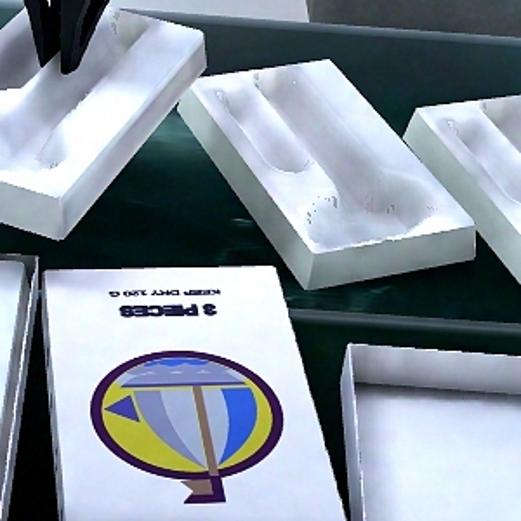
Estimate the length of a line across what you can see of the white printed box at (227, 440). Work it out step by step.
Actual size ≈ 11.2 cm
Endpoints: (53, 455), (322, 433)
Size in pixels = √((322 - 53)² + (455 - 433)²) = 270 px
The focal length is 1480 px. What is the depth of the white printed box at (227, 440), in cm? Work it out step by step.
Depth = focal length · actual size / size in pixels = 1480 · 11.2 / 270 = 61.4 cm
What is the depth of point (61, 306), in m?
0.667
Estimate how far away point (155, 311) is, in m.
0.668
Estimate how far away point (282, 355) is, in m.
0.650
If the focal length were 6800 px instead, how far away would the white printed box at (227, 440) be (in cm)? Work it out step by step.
Depth = focal length · actual size / size in pixels = 6800 · 11.2 / 270 = 282.1 cm
